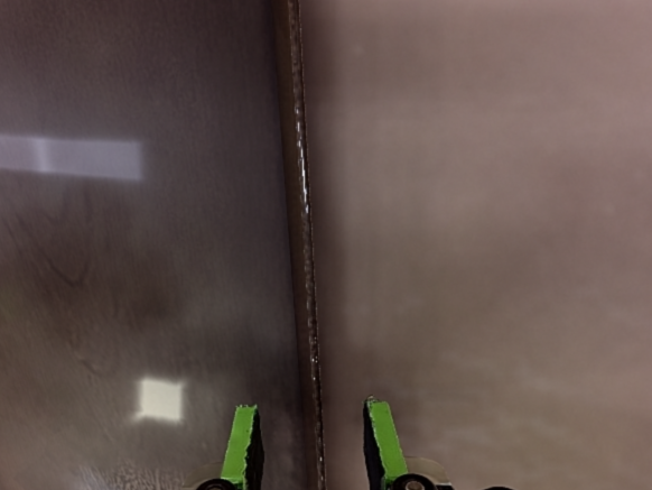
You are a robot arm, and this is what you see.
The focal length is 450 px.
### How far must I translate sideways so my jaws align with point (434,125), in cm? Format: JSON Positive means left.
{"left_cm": -3.5}

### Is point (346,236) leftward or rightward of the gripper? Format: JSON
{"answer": "right"}

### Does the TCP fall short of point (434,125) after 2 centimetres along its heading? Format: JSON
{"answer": false}

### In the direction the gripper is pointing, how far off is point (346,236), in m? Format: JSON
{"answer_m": 0.020}

